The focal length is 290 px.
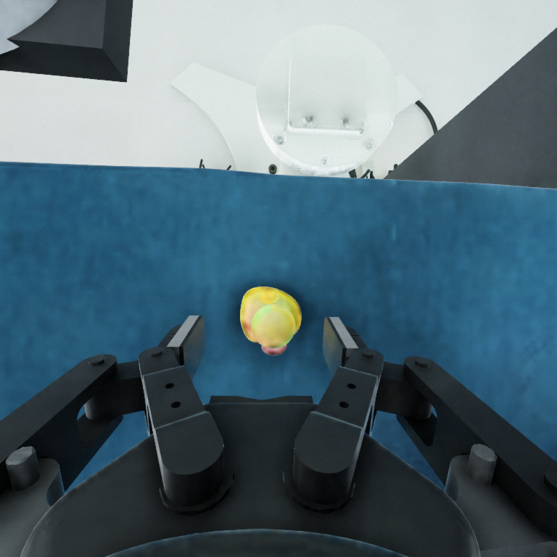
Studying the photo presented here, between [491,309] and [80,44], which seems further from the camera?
[491,309]

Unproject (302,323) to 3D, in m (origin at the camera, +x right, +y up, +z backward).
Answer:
(0.015, -0.029, -0.187)

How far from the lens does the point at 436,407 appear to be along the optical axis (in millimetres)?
88

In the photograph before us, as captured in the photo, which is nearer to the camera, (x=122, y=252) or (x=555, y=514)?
(x=555, y=514)

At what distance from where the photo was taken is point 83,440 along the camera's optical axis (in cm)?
9.3

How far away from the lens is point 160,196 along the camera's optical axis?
183mm

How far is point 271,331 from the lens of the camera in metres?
0.146

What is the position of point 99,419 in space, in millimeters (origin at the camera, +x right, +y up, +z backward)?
(-62, -49, -101)

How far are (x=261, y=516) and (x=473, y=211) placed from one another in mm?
210

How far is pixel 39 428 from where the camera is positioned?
0.072 m

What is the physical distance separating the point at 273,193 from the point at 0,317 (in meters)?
0.187

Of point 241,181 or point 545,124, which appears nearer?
point 241,181

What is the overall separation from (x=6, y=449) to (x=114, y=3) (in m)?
0.222

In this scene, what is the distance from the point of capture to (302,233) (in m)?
0.187

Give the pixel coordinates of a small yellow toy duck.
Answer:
(272, 331)

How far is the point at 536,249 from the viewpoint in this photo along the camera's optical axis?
19.2cm

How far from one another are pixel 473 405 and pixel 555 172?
0.935 ft

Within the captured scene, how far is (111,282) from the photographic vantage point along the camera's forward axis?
0.182 m
